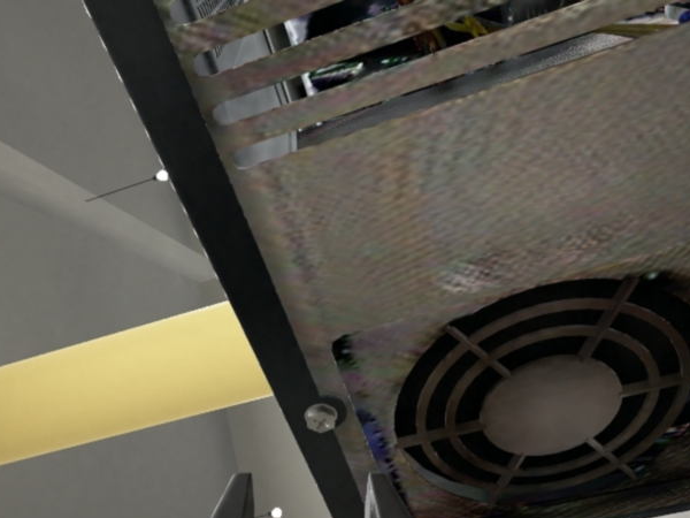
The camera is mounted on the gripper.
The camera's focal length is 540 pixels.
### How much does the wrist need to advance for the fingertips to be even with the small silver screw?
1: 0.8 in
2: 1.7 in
1

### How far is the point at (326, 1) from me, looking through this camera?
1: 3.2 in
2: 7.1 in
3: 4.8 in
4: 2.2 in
1

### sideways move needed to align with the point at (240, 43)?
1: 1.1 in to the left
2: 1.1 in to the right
1

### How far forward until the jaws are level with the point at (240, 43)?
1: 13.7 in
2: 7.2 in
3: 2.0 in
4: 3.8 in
2

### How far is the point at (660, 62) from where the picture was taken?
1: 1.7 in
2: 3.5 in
2

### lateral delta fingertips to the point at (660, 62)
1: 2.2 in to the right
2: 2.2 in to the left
1

